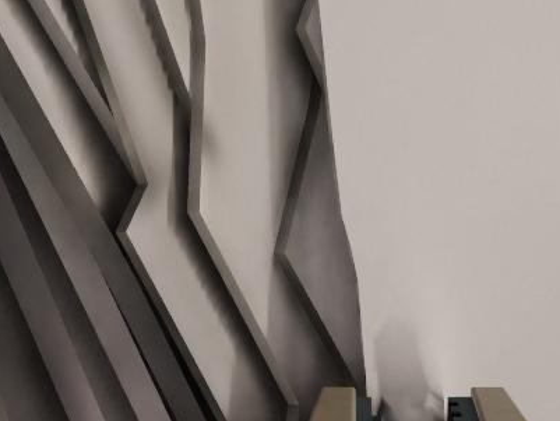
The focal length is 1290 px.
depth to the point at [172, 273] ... 0.157 meters
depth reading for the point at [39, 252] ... 0.173 meters
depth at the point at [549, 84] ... 0.230 meters
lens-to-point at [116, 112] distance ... 0.153 meters
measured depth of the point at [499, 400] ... 0.153 meters
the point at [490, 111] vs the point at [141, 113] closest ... The point at [141, 113]
